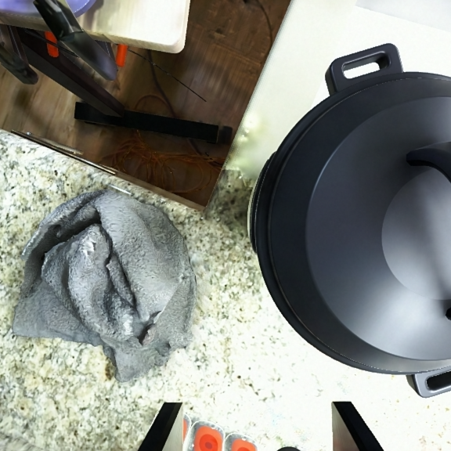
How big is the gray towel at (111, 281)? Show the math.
Actual span ≈ 26.6 cm
Edge pixels: (26, 243), (193, 319)
Span in pixels = √((193 - 26)² + (319 - 243)²) = 183 px
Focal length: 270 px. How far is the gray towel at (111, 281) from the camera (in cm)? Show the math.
Distance = focal length · actual span / span in pixels = 270 · 26.6 / 183 = 39.2 cm
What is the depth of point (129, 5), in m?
0.38
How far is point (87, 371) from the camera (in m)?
0.46
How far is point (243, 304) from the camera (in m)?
0.46
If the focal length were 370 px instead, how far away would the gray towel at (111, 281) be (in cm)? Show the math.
Distance = focal length · actual span / span in pixels = 370 · 26.6 / 183 = 53.8 cm
